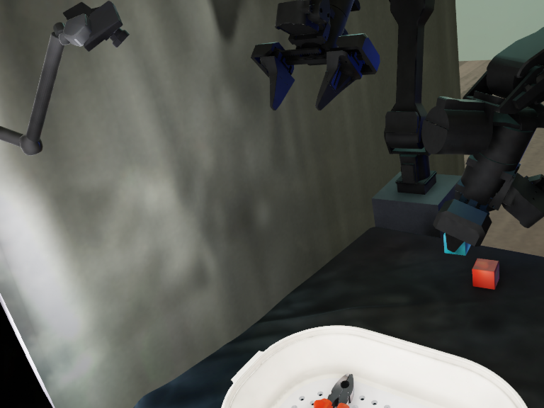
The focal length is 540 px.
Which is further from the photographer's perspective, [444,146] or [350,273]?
[350,273]

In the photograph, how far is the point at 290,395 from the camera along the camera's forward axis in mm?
649

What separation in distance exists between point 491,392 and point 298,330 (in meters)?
0.283

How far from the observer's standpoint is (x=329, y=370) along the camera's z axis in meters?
0.671

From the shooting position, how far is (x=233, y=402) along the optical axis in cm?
60.0

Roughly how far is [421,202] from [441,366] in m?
0.508

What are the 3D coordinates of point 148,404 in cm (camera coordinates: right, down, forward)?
(-15.6, 25.2, 68.1)

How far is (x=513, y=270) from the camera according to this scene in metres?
0.792

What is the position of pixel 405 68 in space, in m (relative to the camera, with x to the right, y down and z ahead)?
(0.253, -0.257, 1.023)

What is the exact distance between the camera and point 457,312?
732 mm

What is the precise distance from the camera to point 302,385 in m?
0.660

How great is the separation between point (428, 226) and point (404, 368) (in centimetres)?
49.1

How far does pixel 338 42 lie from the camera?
712 mm

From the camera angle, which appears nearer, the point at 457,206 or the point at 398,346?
the point at 398,346

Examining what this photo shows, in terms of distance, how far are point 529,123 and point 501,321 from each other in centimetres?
25.4

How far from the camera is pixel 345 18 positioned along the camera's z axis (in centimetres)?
77.6

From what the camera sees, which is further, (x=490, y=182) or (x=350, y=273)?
(x=350, y=273)
